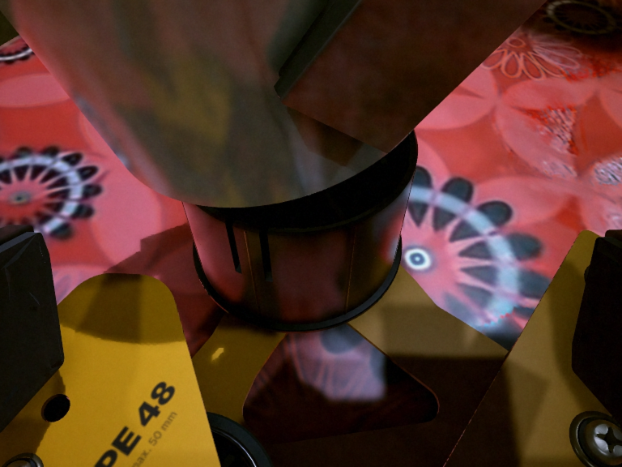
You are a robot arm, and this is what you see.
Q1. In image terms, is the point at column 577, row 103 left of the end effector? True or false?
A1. false

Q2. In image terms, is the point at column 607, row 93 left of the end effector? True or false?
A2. false

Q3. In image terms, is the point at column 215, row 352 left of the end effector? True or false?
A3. true

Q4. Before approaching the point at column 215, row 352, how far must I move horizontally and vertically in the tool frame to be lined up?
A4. left by 0.03 metres and down by 0.05 metres

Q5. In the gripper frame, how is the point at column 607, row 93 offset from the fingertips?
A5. right by 0.16 metres, up by 0.03 metres and forward by 0.20 metres

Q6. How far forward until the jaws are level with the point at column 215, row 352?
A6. about 0.07 metres

